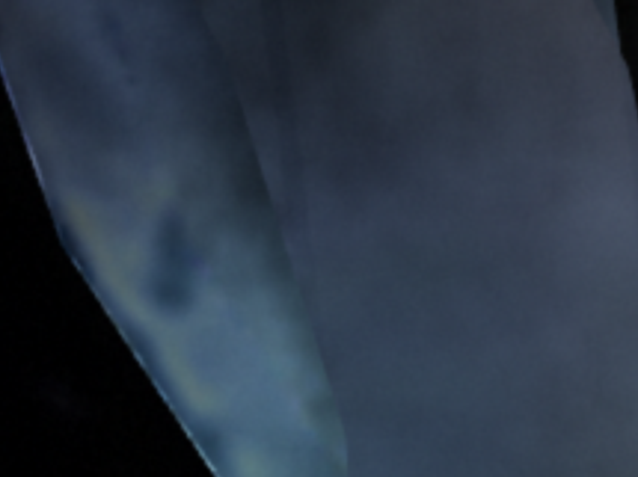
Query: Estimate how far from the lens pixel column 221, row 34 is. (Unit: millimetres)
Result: Roughly 225 mm from the viewpoint.
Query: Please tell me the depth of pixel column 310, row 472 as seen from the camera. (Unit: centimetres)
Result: It's roughly 25.7 cm from the lens.
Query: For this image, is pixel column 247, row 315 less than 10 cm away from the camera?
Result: No
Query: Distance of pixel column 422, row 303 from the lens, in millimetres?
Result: It's 222 mm away.
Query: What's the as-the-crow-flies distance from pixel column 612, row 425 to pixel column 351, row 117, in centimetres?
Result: They're about 7.1 cm apart.
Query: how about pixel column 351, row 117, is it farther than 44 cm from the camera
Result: No
